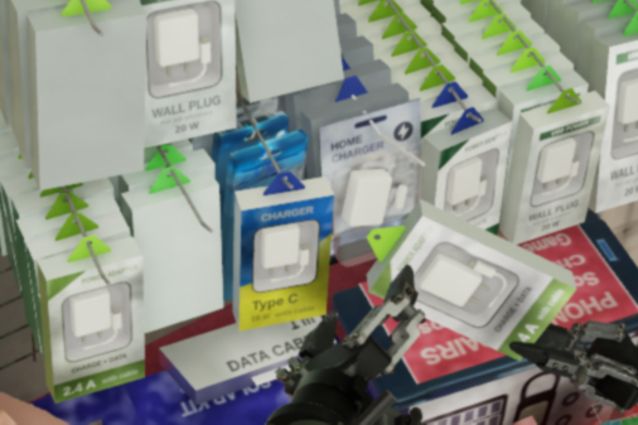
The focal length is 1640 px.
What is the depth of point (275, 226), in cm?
155.1
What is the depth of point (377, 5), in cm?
173.4
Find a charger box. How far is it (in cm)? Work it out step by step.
Location: (470, 294)
Edge pixels: (442, 325), (487, 230)
Size in pixels = sqrt((487 - 442)**2 + (325 - 230)**2) = 105 px
Real size ~ 9.6 cm
Distance = focal length * real size / size in pixels = 1640 * 9.6 / 105 = 149.9 cm
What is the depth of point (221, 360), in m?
1.754
